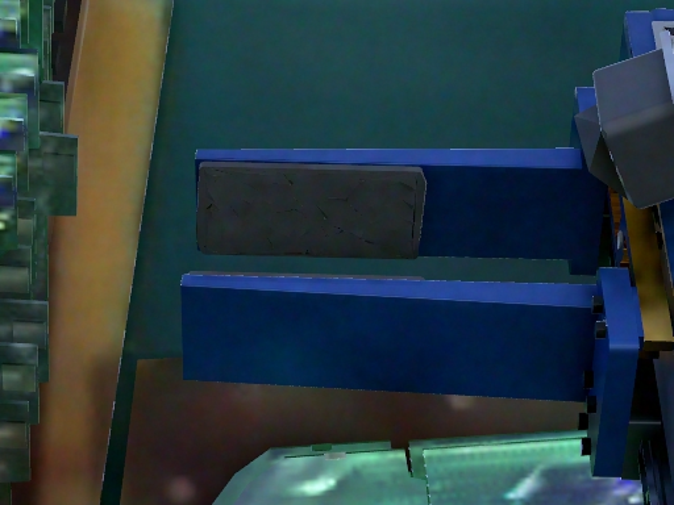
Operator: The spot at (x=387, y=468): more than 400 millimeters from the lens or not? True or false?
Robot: True
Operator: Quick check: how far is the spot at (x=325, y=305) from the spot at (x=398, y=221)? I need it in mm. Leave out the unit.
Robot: 49
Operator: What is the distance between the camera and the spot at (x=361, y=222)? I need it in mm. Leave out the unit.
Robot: 507
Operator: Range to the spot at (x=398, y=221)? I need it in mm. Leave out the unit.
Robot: 507
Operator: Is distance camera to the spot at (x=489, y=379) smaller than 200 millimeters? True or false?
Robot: False
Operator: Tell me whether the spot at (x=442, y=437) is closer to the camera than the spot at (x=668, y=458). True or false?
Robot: False
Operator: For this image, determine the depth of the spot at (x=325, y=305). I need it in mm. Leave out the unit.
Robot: 464
